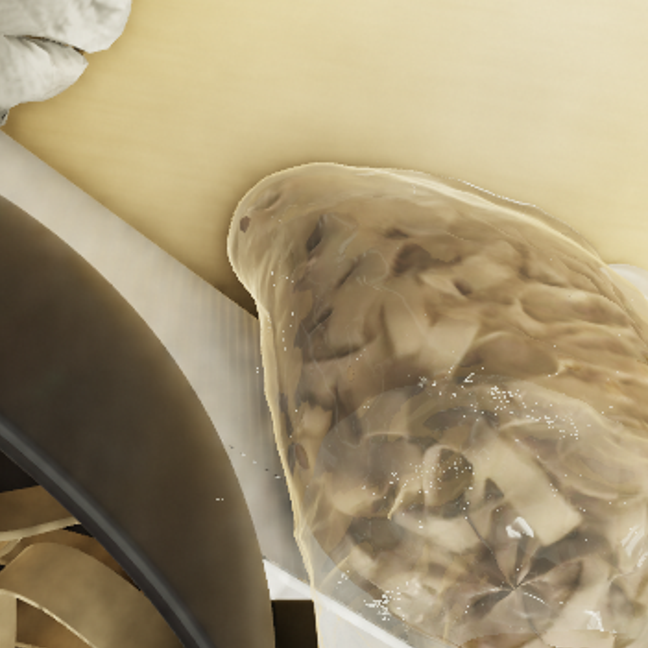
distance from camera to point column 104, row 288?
I'd estimate 0.112 meters.

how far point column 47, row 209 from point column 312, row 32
0.122 meters

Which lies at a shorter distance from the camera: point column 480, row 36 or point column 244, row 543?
Should be point column 244, row 543.

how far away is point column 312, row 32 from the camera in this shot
Somewhere near 0.347 meters.

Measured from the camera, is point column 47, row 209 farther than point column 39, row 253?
yes

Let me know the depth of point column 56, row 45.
About 0.332 meters from the camera.

